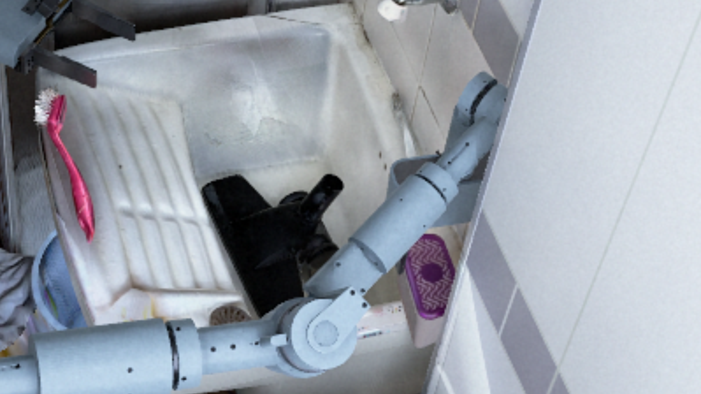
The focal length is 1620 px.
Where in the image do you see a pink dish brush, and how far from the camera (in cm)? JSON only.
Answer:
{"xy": [48, 118], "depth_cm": 219.5}

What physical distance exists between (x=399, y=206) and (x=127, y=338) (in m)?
0.328

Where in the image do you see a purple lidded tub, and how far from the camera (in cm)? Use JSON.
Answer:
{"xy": [427, 329], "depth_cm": 202.2}

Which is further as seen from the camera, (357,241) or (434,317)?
(434,317)

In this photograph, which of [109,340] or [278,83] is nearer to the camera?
[109,340]

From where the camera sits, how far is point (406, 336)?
82.72 inches

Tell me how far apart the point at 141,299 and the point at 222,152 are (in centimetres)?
47.3

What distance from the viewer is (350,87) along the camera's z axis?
7.790 ft

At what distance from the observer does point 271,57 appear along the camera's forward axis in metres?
2.407

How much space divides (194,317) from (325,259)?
37.8 centimetres

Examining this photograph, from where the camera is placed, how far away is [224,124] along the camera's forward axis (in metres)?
2.464

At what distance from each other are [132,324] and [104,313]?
53.5 cm

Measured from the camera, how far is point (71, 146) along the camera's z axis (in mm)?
2211

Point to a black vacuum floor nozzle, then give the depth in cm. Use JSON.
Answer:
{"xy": [259, 245], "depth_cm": 241.4}

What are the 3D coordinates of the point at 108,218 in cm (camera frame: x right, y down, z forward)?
(-31.7, 2.8, 214.8)

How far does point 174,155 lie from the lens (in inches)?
90.76

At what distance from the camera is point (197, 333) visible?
153.0 cm

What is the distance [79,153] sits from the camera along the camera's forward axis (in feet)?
7.243

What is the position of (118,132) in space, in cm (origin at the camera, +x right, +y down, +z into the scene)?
(-32.1, -8.9, 227.1)

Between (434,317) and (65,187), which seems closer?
(434,317)
